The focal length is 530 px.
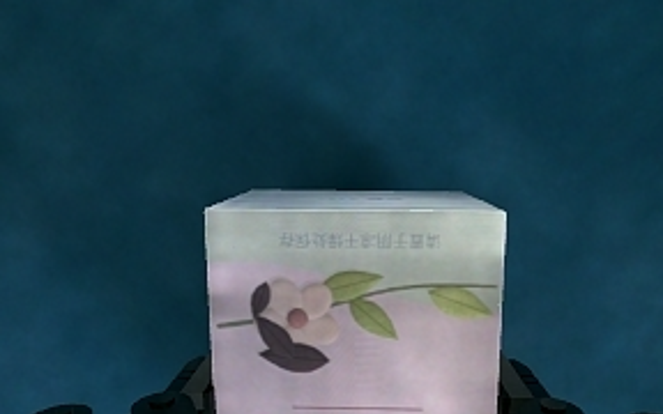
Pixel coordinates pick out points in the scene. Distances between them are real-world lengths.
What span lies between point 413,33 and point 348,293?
10.8cm

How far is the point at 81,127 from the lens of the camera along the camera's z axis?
0.641 feet

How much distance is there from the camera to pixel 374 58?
187 millimetres

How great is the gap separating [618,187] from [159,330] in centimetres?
17.6

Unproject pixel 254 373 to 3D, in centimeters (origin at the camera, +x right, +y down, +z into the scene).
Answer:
(-1.7, 3.7, 11.5)

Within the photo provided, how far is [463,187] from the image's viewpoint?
190mm

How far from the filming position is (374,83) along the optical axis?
18.8 cm

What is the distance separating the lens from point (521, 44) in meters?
0.184

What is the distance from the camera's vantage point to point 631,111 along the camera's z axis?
0.605ft

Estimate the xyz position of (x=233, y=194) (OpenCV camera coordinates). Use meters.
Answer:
(-0.035, -0.004, 0.195)

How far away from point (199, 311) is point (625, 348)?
16.2cm

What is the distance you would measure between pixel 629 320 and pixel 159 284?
17.7cm

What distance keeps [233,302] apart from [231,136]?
0.092 metres

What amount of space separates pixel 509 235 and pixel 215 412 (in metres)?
0.123

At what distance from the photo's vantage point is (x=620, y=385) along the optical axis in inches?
7.66

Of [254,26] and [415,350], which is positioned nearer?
[415,350]

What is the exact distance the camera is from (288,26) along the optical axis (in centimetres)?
18.8

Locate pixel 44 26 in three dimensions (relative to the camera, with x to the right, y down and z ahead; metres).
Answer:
(-0.098, -0.060, 0.192)

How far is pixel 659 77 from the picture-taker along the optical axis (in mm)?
183
